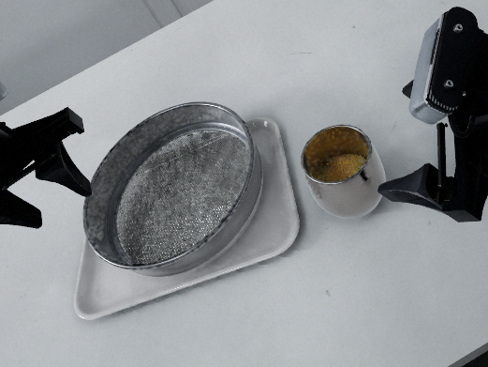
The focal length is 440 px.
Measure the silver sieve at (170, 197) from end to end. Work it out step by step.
Physical size ≈ 20.5 cm
Edge pixels: (106, 261), (245, 123)
Size in the image = √((245 − 106)² + (261 − 123)²) = 196 px
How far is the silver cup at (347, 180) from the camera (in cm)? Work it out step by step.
Physical size ≈ 9.0 cm
Edge pixels: (324, 128), (363, 215)
Size in the image = √((363 − 324)² + (215 − 128)²) = 95 px
Depth = focal length × physical size / size in the image = 440 × 9.0 / 95 = 41.7 cm
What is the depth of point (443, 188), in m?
0.317
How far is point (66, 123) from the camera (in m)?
0.386
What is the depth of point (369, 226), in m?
0.428
